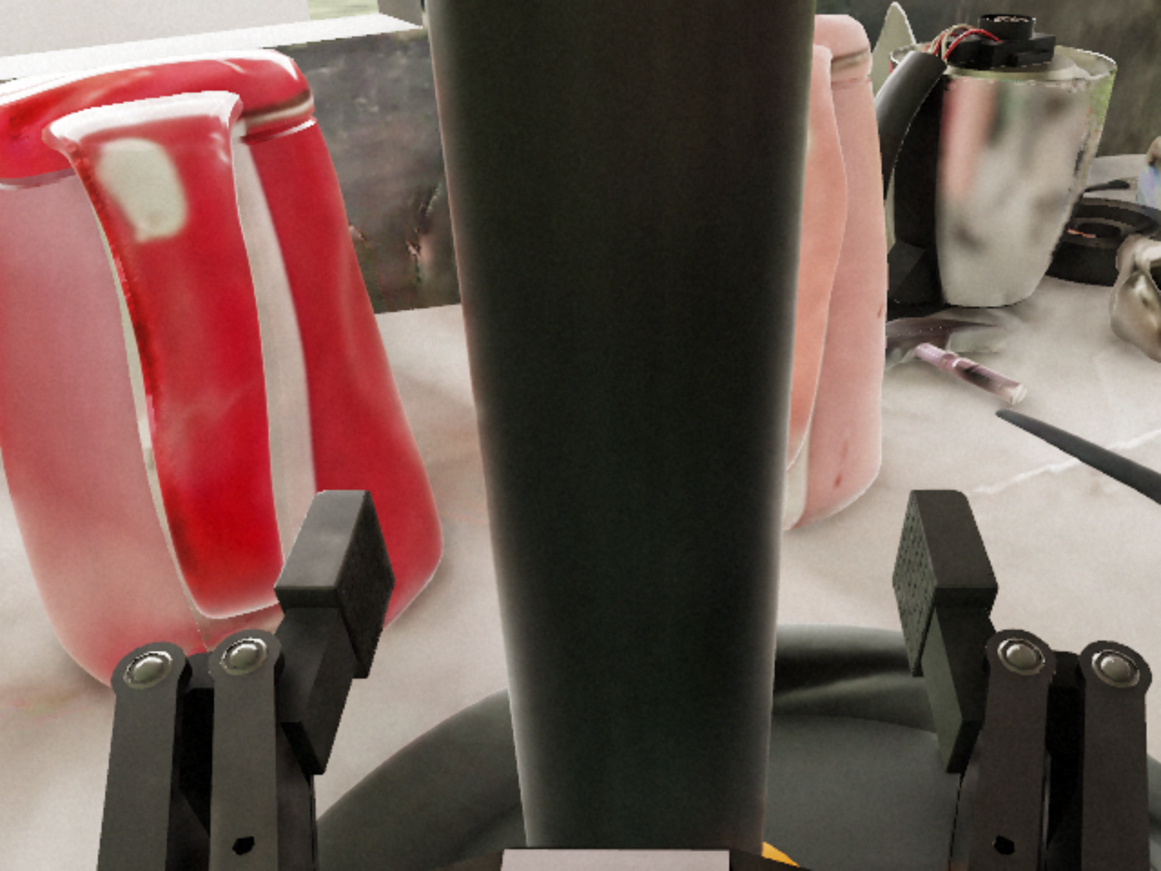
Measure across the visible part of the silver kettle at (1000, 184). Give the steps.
Physical size ≈ 21.2 cm
Edges: (992, 14), (1007, 306)
Apparent size = √((1007 - 992)² + (306 - 14)²) = 292 px
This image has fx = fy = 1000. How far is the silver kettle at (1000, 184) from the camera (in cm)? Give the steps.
Depth = focal length · physical size / apparent size = 1000 · 21.2 / 292 = 72.6 cm
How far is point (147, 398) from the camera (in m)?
0.32
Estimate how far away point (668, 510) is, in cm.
12.5
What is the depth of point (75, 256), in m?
0.35
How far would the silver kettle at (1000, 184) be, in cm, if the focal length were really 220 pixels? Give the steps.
Depth = focal length · physical size / apparent size = 220 · 21.2 / 292 = 16.0 cm
